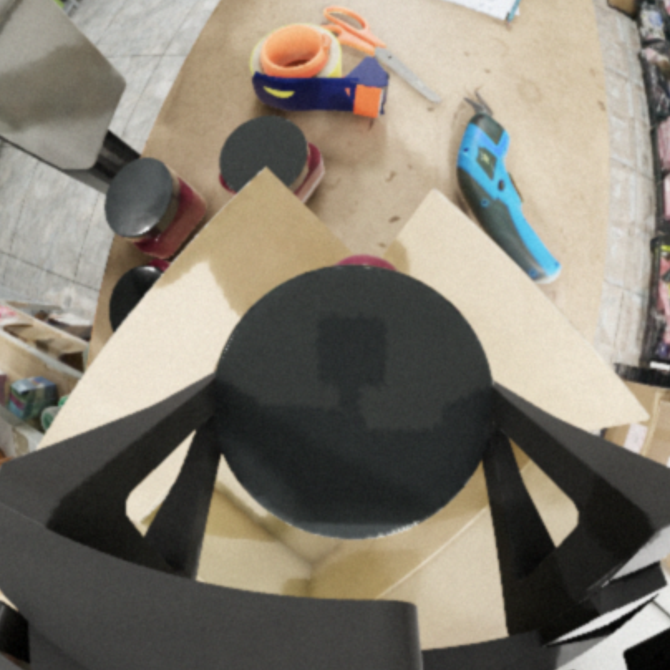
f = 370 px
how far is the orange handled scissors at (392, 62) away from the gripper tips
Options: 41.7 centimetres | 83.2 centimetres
41.7 centimetres

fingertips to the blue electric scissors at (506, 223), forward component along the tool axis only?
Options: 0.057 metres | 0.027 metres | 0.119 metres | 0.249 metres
0.249 metres

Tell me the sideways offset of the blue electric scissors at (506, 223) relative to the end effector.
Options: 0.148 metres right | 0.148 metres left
0.148 metres right

